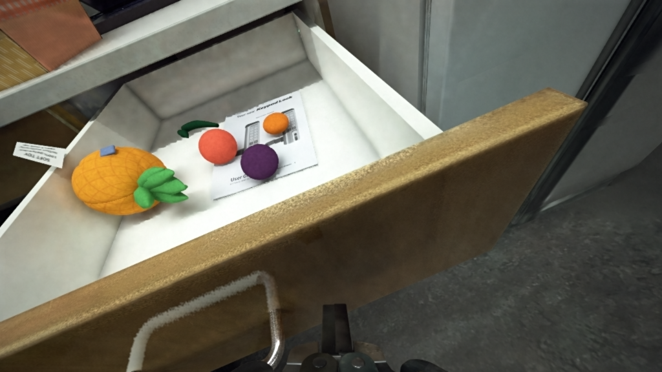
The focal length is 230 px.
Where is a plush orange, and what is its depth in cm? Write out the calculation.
Location: (280, 119)
Opposite edges: (263, 123), (288, 123)
Apparent size = 288 - 263 = 25 px
Real size: about 3.9 cm
Depth = focal length * real size / apparent size = 230 * 3.9 / 25 = 35.9 cm
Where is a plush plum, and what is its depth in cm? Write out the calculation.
Location: (258, 168)
Opposite edges: (240, 162), (278, 162)
Apparent size = 278 - 240 = 38 px
Real size: about 4.7 cm
Depth = focal length * real size / apparent size = 230 * 4.7 / 38 = 28.4 cm
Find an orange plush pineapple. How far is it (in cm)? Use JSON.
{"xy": [141, 189], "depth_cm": 27.0}
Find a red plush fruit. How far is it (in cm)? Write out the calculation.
Location: (215, 151)
Opposite edges: (217, 128), (217, 163)
Apparent size = 163 - 128 = 35 px
Real size: about 5.0 cm
Depth = focal length * real size / apparent size = 230 * 5.0 / 35 = 32.9 cm
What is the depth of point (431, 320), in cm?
75.2
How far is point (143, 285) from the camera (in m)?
0.096
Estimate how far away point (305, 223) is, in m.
0.094
